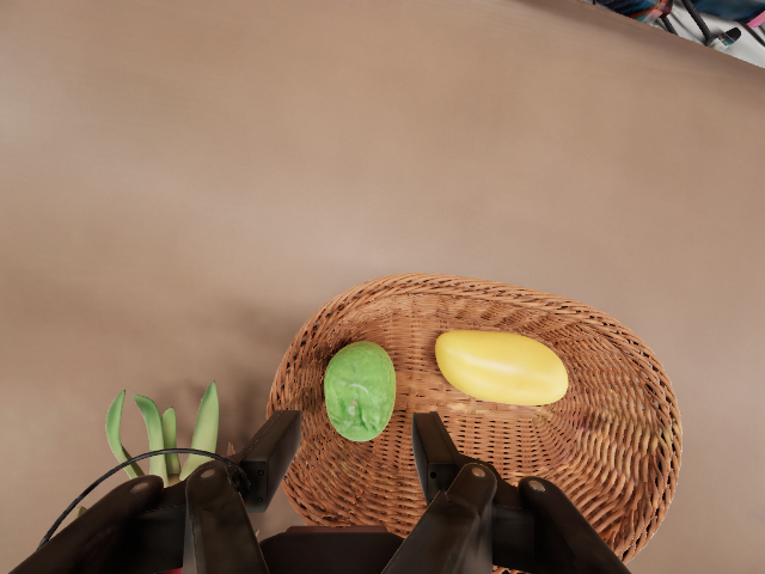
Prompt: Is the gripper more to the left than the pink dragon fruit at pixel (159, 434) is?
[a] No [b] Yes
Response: [a]

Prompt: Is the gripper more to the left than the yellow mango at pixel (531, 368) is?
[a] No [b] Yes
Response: [b]

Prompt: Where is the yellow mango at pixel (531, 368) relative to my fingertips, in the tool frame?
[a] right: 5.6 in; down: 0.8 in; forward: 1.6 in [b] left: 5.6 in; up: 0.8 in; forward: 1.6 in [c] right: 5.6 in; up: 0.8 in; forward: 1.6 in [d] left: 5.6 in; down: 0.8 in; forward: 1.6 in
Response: [c]

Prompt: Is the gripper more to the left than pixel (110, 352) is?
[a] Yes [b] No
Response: [b]

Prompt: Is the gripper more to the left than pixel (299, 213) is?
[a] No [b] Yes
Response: [a]

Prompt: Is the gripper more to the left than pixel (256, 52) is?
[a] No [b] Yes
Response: [a]

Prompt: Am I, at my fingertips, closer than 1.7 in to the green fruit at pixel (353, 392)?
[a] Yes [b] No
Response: [a]

